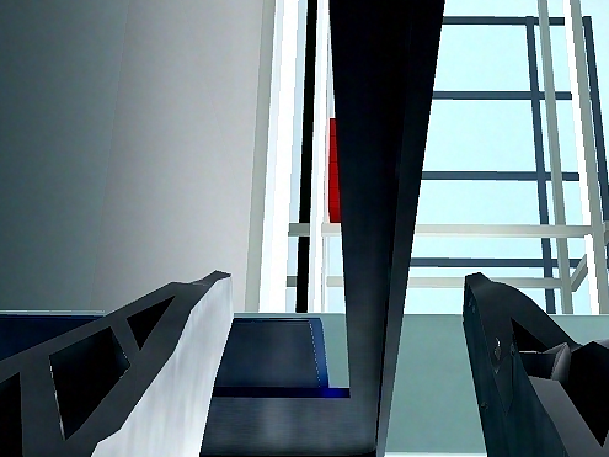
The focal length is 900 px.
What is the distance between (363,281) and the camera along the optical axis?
8.4cm

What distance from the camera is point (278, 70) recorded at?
1.926m

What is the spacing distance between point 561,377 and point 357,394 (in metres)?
0.063

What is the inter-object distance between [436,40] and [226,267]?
1190 mm

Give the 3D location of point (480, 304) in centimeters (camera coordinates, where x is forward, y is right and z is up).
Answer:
(7.6, 1.5, -0.7)

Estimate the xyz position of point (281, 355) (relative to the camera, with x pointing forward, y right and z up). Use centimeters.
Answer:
(11.4, -0.3, -1.6)

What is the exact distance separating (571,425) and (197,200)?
3.191ft

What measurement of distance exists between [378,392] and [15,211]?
0.408 m

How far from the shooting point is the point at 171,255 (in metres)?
0.882

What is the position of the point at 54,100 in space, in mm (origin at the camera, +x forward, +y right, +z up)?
(557, -151, 77)

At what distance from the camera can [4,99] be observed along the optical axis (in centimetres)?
48.2

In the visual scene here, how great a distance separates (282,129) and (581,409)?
6.239 ft

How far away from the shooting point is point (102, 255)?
65.5cm

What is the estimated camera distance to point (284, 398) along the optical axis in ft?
0.423

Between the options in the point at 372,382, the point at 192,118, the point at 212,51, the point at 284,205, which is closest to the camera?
the point at 372,382

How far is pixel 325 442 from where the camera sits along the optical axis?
160mm

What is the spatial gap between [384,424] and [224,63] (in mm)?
1109

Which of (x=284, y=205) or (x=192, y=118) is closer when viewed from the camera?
(x=192, y=118)

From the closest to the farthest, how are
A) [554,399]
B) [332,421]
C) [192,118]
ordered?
[554,399] < [332,421] < [192,118]

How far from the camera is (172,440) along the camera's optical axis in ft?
0.215

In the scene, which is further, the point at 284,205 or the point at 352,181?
the point at 284,205

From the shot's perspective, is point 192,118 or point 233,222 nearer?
point 192,118

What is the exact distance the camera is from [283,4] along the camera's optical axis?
6.544ft
